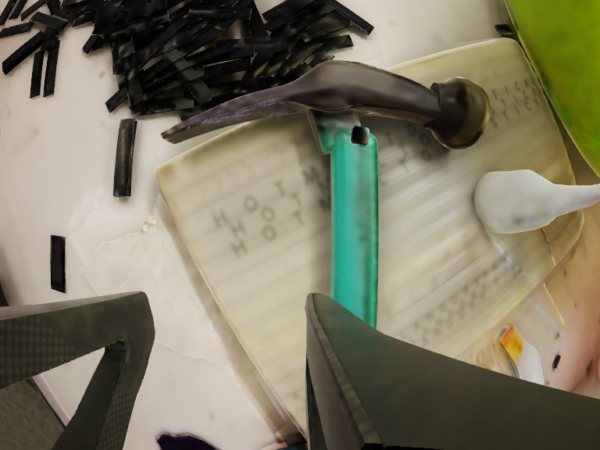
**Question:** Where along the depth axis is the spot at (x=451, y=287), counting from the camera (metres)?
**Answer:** It's about 0.151 meters away.

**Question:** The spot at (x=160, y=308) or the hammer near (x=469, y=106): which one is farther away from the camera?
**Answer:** That's the spot at (x=160, y=308).

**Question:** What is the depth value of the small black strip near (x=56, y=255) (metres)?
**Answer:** 0.138 meters, roughly.

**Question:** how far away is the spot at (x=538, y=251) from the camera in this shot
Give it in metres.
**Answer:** 0.163 meters from the camera.

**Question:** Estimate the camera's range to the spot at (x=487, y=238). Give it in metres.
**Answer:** 0.155 meters from the camera.

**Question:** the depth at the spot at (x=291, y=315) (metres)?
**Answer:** 0.137 meters.

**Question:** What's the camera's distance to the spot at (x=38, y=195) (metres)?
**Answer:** Around 0.137 meters.

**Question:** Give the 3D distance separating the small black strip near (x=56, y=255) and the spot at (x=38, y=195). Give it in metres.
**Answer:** Best guess: 0.038 meters.

